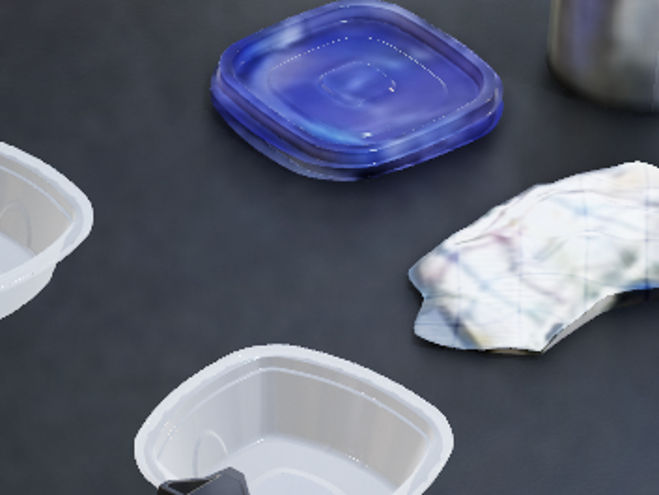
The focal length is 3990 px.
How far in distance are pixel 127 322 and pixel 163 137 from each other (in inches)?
8.86

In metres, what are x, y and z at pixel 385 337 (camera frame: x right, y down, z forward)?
(0.038, 0.061, 2.709)

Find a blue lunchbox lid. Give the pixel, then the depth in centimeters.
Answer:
(378, 170), 286.3 centimeters

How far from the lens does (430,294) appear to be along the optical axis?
107.79 inches

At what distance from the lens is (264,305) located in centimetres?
273.3

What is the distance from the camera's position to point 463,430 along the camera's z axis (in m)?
2.63

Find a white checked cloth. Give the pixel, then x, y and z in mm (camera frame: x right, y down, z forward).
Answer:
(559,269), at (158, 15, 2744)

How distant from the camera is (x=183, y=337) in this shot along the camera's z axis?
8.857 feet

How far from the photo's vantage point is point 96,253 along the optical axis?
2774mm

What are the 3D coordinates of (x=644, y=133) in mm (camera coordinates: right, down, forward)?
(231, -83, 2923)

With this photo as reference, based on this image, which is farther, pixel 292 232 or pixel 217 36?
pixel 217 36

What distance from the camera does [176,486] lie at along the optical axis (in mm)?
2404

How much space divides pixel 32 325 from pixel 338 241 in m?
0.23

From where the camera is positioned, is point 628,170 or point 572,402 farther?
point 628,170

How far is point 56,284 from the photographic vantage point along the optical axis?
2742 millimetres

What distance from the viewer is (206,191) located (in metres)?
2.84

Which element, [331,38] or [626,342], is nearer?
[626,342]

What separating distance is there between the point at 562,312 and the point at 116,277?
0.31m

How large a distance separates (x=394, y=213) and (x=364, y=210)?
0.02 metres
